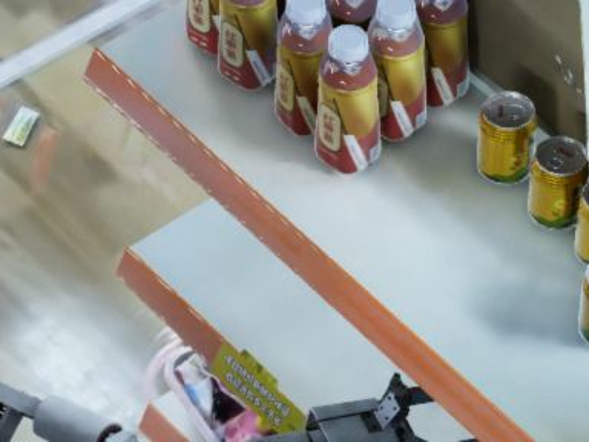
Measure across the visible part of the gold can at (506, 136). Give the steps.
True size ≈ 10.7 cm
Endpoints: (503, 185), (509, 90)
Apparent size = √((509 - 503)² + (185 - 90)²) = 95 px
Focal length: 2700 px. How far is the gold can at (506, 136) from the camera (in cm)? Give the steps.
Depth = focal length · true size / apparent size = 2700 · 10.7 / 95 = 304.1 cm
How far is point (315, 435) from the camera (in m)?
3.021
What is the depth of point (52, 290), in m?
4.609
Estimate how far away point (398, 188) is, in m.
3.035
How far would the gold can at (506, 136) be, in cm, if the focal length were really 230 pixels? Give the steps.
Depth = focal length · true size / apparent size = 230 · 10.7 / 95 = 25.9 cm
